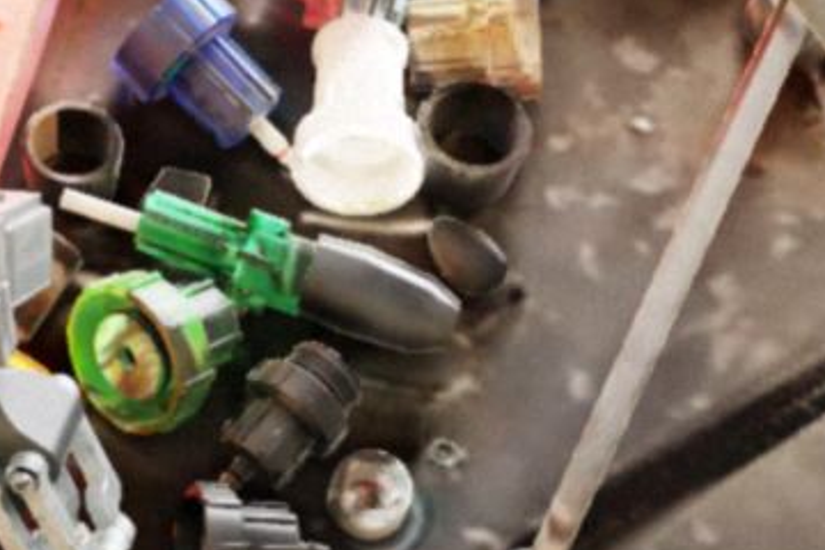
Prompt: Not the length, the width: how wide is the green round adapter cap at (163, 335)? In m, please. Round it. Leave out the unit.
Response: 0.06

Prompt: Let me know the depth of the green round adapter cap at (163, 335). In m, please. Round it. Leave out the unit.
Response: 0.68

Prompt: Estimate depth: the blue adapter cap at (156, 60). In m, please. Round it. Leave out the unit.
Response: 0.76

